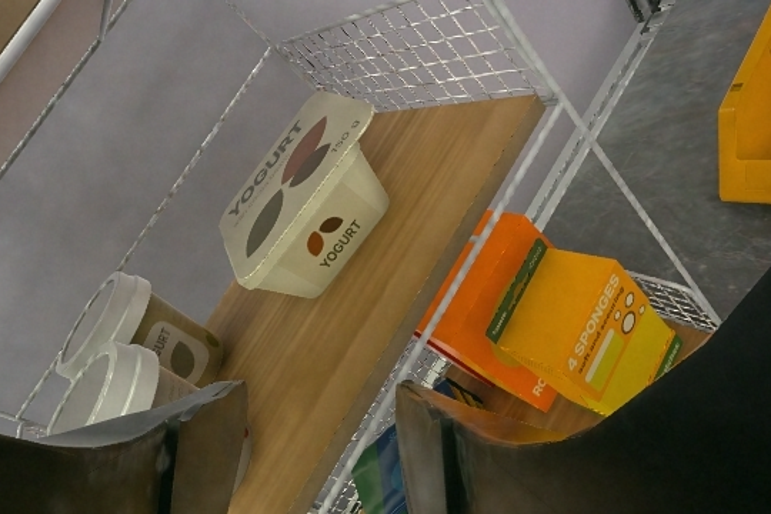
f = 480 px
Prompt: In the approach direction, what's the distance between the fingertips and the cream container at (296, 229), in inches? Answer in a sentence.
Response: The axial distance from the jaws to the cream container at (296, 229) is 4.2 inches.

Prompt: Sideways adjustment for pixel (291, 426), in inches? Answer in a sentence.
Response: I need to move sideways to line up with pixel (291, 426), and the move is 0.7 inches left.

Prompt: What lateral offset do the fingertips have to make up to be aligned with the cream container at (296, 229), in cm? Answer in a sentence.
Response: Measured left/right from the fingertips, the cream container at (296, 229) sits 1.7 centimetres left.

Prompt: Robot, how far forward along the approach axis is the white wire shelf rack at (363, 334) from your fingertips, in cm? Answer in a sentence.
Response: Moving straight along its axis, the tool tip reaches the level of the white wire shelf rack at (363, 334) after 7.1 centimetres.

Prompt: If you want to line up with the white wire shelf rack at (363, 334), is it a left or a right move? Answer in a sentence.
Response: To grasp the white wire shelf rack at (363, 334), the jaws have to slide right.

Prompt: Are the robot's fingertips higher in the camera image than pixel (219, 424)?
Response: Yes.

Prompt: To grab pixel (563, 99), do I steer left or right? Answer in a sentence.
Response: With the gripper as reference, pixel (563, 99) sits to the right.

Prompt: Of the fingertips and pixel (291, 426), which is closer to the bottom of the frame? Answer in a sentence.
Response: Pixel (291, 426) is nearer the bottom of the frame than the fingertips.

